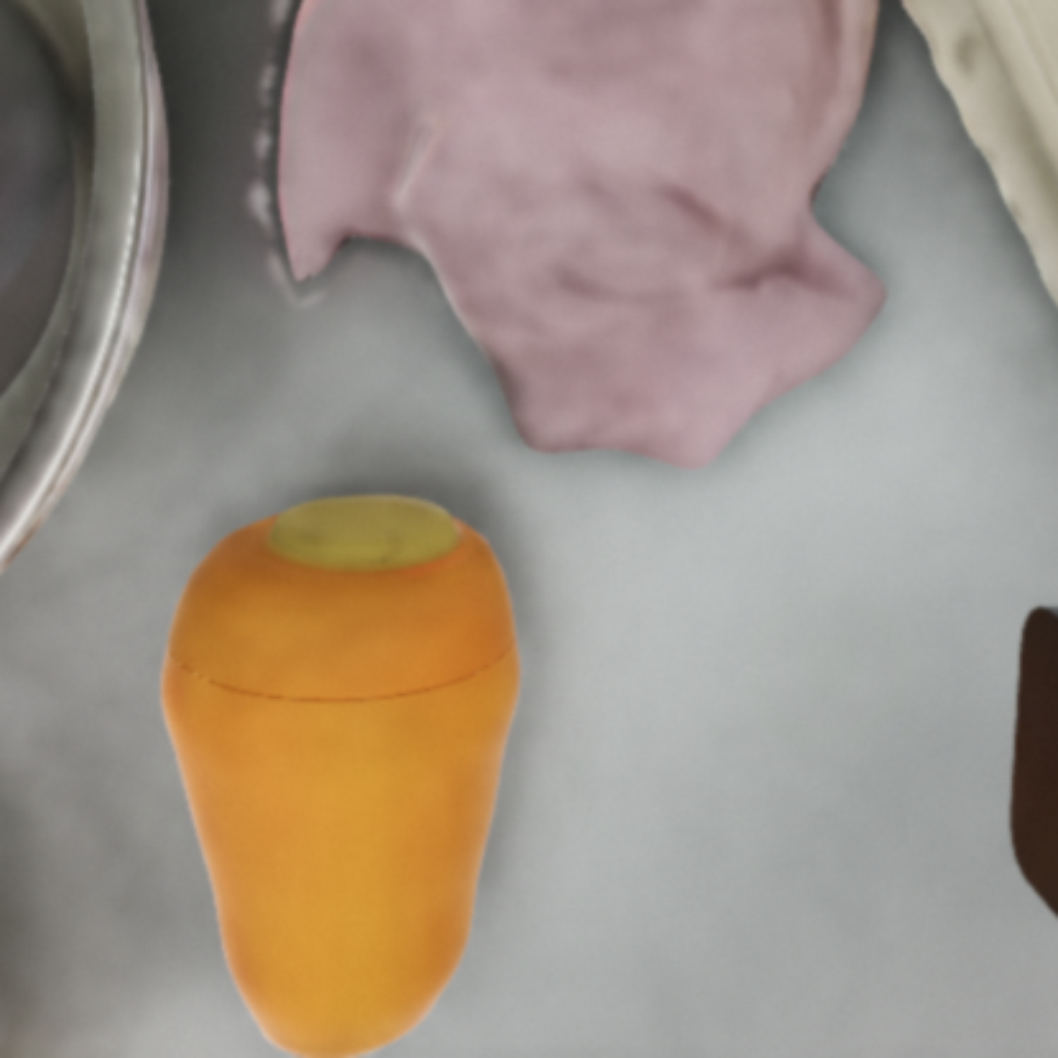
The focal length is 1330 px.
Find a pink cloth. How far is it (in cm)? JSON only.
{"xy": [694, 6], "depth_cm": 26.6}
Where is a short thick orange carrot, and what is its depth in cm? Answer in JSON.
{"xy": [388, 880], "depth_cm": 26.2}
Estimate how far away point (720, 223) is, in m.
0.264
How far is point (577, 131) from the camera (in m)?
0.263
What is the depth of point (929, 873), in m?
0.296
